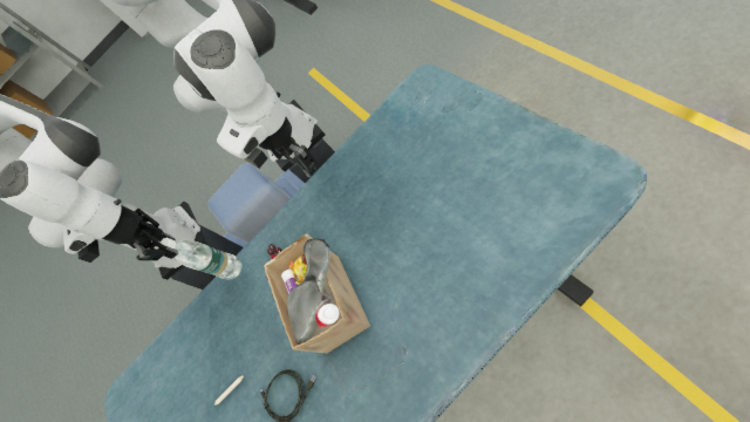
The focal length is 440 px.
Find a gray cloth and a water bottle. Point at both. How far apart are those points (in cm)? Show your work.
Gray cloth: at (304, 298), depth: about 94.9 cm
Water bottle: at (186, 251), depth: about 101.3 cm
Offset across the image: about 29.7 cm
Depth offset = 101.3 - 94.9 = 6.4 cm
Distance = sqrt(offset across the image^2 + depth offset^2) = sqrt(29.7^2 + 6.4^2) = 30.4 cm
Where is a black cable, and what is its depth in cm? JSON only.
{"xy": [309, 383], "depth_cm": 101.7}
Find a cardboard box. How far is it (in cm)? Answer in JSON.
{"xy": [334, 338], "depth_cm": 96.4}
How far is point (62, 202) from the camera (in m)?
0.762
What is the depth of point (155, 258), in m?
0.941
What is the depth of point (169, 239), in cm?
98.8
